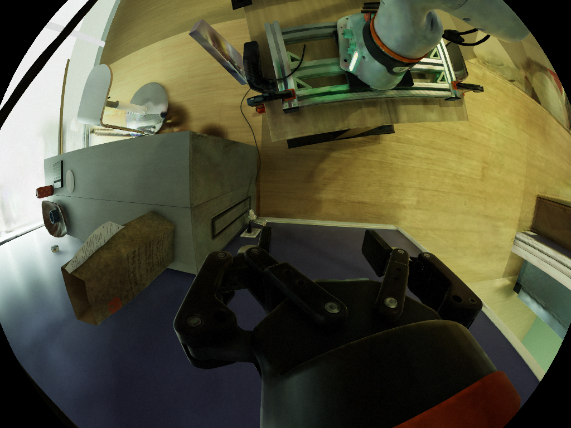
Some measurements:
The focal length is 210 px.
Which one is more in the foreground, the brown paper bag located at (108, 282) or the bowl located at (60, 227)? brown paper bag
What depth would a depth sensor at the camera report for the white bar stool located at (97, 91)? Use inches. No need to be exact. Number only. 29
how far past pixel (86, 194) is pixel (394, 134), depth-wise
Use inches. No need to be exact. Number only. 20
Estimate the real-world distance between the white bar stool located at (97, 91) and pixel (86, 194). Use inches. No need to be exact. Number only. 27
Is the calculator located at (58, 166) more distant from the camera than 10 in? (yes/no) Yes
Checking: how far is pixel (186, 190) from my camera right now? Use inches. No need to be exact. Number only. 22
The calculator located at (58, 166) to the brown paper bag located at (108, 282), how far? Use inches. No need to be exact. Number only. 37
